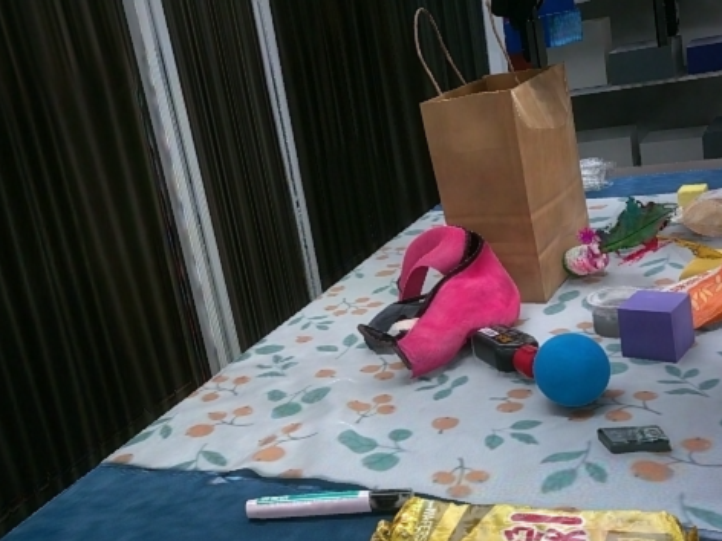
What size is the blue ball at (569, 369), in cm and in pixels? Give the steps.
True size ≈ 6.2 cm
Endpoints: (534, 369), (610, 369)
Apparent size = 610 − 534 = 76 px
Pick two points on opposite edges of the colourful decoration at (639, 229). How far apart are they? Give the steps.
True size ≈ 7.3 cm
Endpoints: (636, 192), (643, 259)
Apparent size = √((643 − 636)² + (259 − 192)²) = 67 px
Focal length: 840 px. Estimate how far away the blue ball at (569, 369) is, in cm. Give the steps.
Distance from the camera = focal length × true size / apparent size = 840 × 6.2 / 76 = 68.5 cm
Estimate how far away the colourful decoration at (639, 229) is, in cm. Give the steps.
Distance from the camera = focal length × true size / apparent size = 840 × 7.3 / 67 = 91.5 cm
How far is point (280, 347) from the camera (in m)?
1.03
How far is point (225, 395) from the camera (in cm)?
92.8
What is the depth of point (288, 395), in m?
0.89
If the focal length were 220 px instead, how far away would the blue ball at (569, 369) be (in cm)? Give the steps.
Distance from the camera = focal length × true size / apparent size = 220 × 6.2 / 76 = 17.9 cm
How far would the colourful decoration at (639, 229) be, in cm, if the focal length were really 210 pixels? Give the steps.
Distance from the camera = focal length × true size / apparent size = 210 × 7.3 / 67 = 22.9 cm
